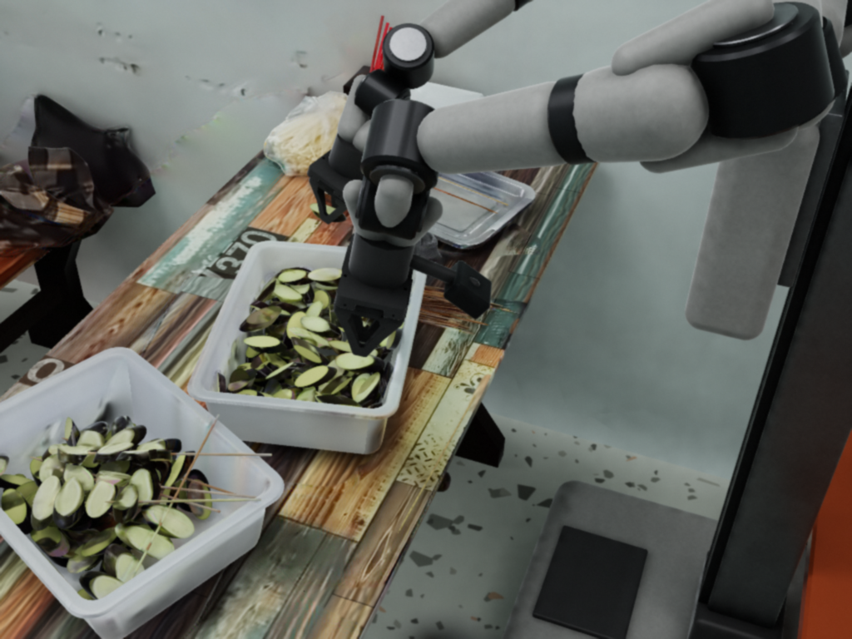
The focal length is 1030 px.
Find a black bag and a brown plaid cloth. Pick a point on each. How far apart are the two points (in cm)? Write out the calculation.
Black bag: pixel (109, 152), depth ~ 218.2 cm
Brown plaid cloth: pixel (59, 194), depth ~ 207.9 cm
Difference in the image plane ~ 12.2 cm
Depth difference = 218.2 - 207.9 = 10.3 cm
Total distance = sqrt(difference in the image plane**2 + depth difference**2) = sqrt(12.2**2 + 10.3**2) = 16.0 cm
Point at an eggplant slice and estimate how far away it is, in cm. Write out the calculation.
Location: (310, 380)
Opposite edges: (297, 386), (334, 367)
Apparent size = sqrt((334 - 297)**2 + (386 - 367)**2) = 42 px
True size ~ 5.0 cm
Distance = focal length * true size / apparent size = 1030 * 5.0 / 42 = 122.6 cm
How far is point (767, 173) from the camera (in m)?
1.085
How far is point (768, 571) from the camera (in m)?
1.472
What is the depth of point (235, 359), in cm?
129.7
